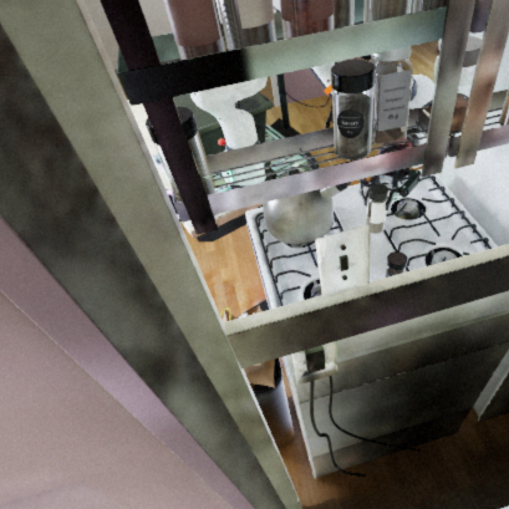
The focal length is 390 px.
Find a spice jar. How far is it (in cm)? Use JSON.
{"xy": [192, 123], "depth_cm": 36.2}
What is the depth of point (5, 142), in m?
0.228
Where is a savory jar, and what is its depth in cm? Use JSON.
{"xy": [354, 93], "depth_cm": 39.6}
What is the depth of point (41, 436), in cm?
38.4
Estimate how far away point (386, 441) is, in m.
1.436
